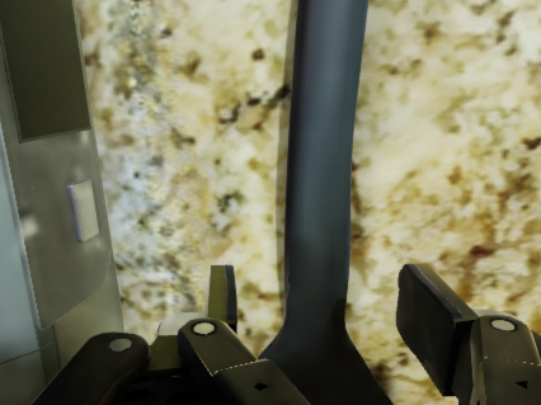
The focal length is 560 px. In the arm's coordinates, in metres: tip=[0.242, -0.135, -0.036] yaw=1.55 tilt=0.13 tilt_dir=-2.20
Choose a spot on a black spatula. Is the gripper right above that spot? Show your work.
Black spatula: at (337, 32)
Spot straight below the gripper: (308, 250)
Error right in the image ≈ 0.006 m
Error up in the image ≈ 0.075 m
Image right, in the arm's axes = (cos(yaw), sin(yaw)) = (cos(1.55), sin(1.55)) = (0.021, 1.000)
Image up, in the arm's axes = (-sin(yaw), cos(yaw)) = (-1.000, 0.021)
Move = error right × image right + error up × image up = 0.006 × (0.021, 1.000) + 0.075 × (-1.000, 0.021) = (-0.075, 0.008) m
Goal = tip + move = (0.242, -0.135) + (-0.075, 0.008) = (0.167, -0.127) m
Distance to move = √((-0.075)² + 0.008²) = 0.075 m
Lined up (within 0.02 m)? 0.075 ≥ 0.02, so no
